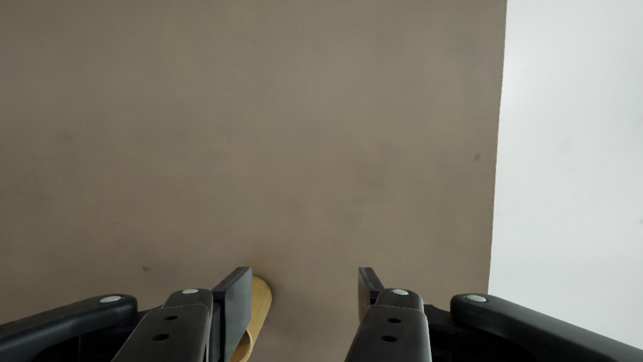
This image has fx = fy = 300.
**Guess how far the surface at (67, 133) is from the lens. I need it in metres.**
0.518

**For the log: distance between the surface at (67, 133) and the surface at (567, 191) in metres?**
0.852

**What's the depth of the surface at (439, 36) in this frame in metres?**
0.484

**How far is the surface at (125, 252) from me, looking through this camera in metres?**
0.538

